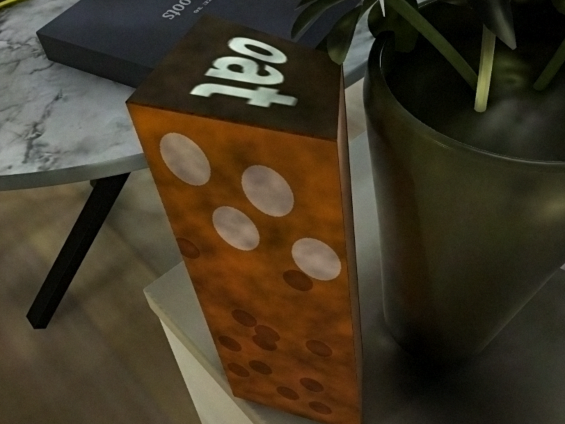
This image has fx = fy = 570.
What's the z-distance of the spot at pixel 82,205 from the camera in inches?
57.5 inches
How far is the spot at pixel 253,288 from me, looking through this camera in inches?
15.1 inches
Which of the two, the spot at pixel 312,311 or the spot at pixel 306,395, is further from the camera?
The spot at pixel 306,395
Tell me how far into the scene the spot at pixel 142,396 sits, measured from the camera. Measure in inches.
43.9 inches
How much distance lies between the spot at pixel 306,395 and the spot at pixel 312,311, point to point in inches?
4.8 inches
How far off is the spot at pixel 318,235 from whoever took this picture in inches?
12.9 inches
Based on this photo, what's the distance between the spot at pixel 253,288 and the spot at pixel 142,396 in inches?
32.9 inches
